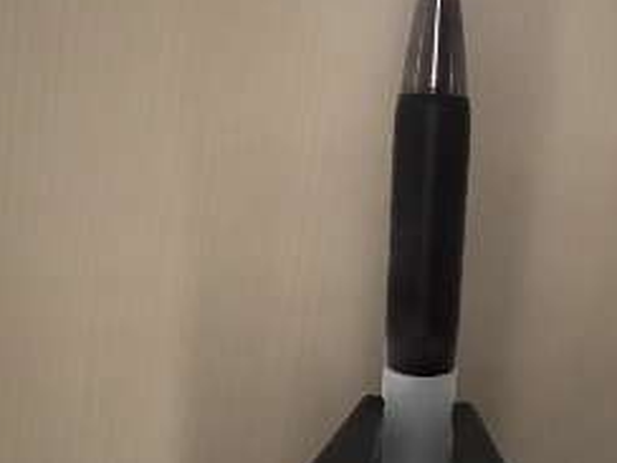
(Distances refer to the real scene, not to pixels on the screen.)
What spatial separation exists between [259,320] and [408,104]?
68 millimetres

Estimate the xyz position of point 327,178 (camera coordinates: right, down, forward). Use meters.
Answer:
(0.004, -0.010, 0.140)

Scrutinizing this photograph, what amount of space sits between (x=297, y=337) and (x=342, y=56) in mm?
56

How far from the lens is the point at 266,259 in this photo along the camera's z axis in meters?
0.146

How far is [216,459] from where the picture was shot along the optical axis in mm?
156

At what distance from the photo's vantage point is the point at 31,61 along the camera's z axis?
0.148 meters

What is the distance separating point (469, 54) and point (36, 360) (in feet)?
0.355

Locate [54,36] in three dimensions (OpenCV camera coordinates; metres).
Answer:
(-0.048, -0.038, 0.146)

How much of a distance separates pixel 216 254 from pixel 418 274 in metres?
0.061

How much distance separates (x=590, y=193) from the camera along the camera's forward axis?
13.1 cm

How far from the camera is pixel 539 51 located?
128mm

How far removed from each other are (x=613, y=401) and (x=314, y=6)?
0.314 ft

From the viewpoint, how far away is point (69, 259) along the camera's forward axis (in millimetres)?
154

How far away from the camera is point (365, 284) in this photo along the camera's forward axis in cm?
14.3

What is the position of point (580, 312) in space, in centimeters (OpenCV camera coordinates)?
(5.3, 1.6, 13.5)

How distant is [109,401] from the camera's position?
0.518 ft

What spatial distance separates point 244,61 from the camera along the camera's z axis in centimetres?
14.0

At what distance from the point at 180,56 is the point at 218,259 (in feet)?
0.131
